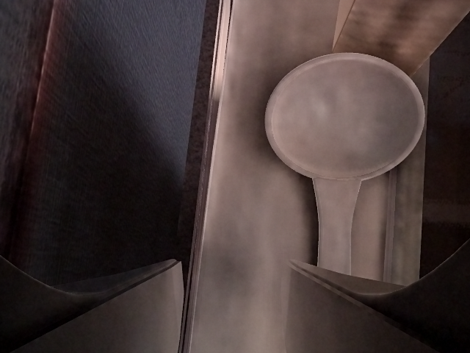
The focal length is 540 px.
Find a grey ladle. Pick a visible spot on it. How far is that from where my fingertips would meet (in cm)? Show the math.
Where the fingertips would meet: pixel (232, 275), depth ≈ 12.7 cm
Grey ladle: pixel (352, 118), depth ≈ 14.4 cm
Forward = object depth − fingertip depth = 14.4 − 12.7 = 1.7 cm
Right of the fingertips ≈ 3.2 cm
Down from the fingertips ≈ -3.9 cm
Distance = √(forward² + right² + down²) = √(1.7² + 3.2² + (-3.9)²) = 5.3 cm
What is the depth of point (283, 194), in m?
0.144
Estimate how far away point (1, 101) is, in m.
0.190
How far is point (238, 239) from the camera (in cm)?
14.2
